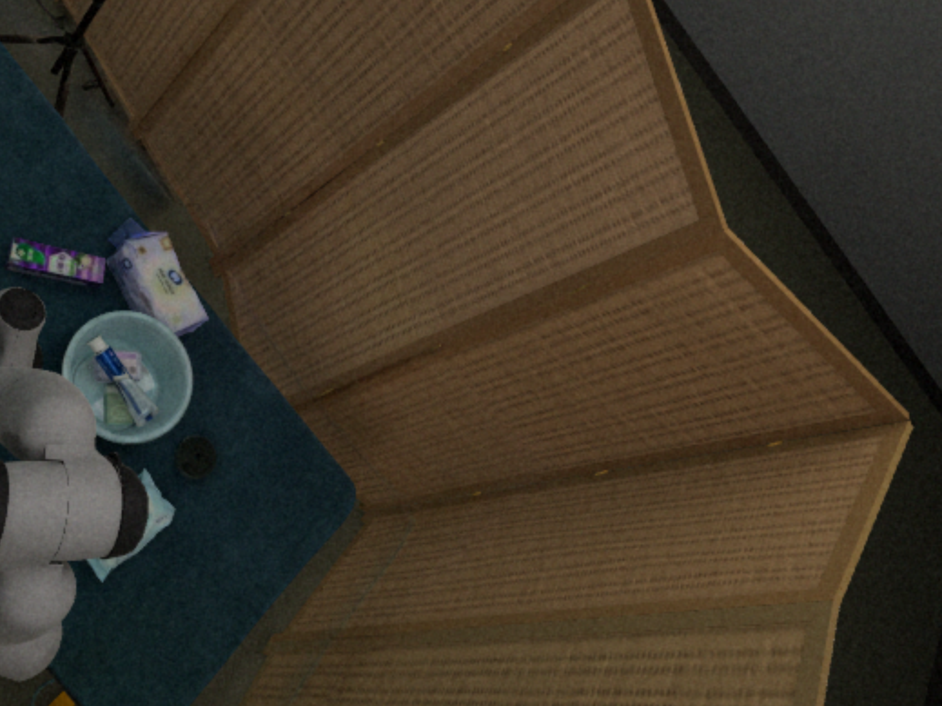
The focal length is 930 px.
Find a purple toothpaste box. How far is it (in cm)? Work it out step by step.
Location: (93, 273)
Edges: (7, 252), (103, 275)
Apparent span = sqrt((103 - 7)^2 + (275 - 252)^2) = 99 px
Real span ≈ 18.6 cm
Distance from the camera = focal length * real span / apparent span = 930 * 18.6 / 99 = 174.7 cm
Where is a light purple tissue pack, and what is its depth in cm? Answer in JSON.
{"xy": [153, 264], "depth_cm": 190.0}
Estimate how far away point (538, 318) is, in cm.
186.5
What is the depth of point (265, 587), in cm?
189.2
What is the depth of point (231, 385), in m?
2.000
